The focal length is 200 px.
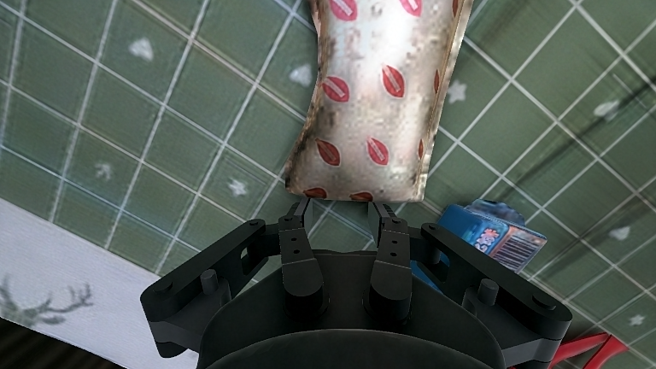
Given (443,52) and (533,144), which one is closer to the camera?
(443,52)

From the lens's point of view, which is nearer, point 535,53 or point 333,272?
point 333,272

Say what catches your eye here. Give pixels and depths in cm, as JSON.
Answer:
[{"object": "red ribbon bow", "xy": [610, 342], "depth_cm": 18.5}, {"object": "gold package", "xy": [410, 68], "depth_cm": 10.9}]

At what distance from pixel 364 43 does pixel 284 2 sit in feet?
0.206

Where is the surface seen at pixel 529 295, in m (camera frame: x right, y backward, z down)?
(0.065, -0.064, 0.036)

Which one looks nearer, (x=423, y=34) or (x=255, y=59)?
(x=423, y=34)

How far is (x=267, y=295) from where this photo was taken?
0.065m

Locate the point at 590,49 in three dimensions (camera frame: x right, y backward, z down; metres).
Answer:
(0.172, -0.128, -0.089)

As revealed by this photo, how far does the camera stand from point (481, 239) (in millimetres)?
127

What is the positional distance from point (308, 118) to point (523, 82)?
0.149 m

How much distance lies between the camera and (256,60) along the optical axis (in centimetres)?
13.4

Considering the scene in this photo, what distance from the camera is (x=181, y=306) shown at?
0.217 feet

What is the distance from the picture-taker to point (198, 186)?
161 millimetres

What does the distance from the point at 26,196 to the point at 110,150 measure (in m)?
0.095

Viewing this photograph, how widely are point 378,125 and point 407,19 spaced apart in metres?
0.055

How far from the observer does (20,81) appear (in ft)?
0.462

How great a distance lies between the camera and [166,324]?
0.063 m

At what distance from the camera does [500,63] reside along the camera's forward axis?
0.431ft
